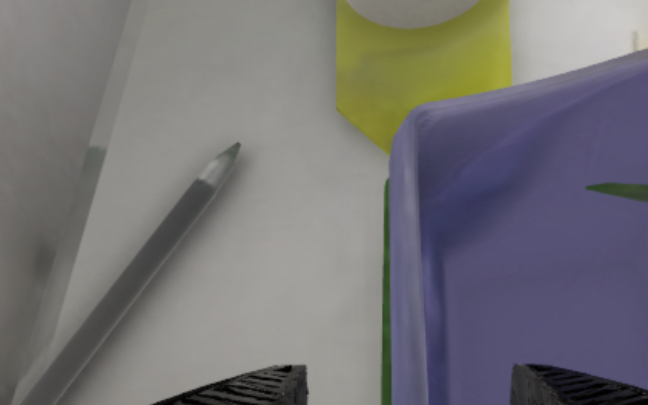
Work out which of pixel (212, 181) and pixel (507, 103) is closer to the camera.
pixel (507, 103)
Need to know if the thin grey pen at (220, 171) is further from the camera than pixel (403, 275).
yes
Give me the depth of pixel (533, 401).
121 mm
